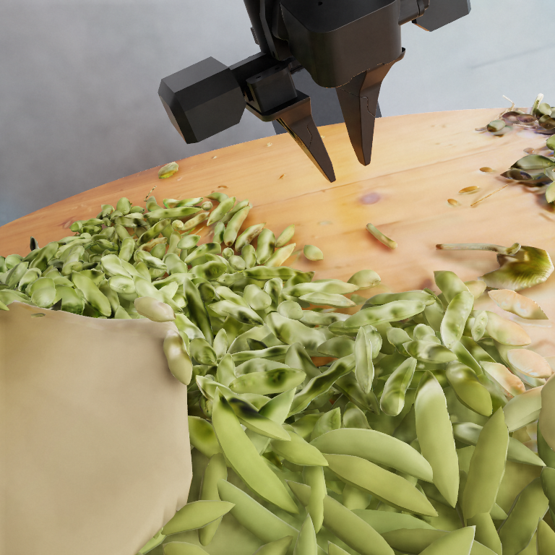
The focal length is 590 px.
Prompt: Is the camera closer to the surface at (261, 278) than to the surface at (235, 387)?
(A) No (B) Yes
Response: (A) No

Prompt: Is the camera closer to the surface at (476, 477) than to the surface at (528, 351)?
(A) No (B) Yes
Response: (B) Yes

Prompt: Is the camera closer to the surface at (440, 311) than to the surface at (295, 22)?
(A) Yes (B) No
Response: (B) No

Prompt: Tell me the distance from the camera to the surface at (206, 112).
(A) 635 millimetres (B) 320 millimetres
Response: (B) 320 millimetres

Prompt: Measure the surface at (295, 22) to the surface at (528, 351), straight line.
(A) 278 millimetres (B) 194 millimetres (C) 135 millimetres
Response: (B) 194 millimetres

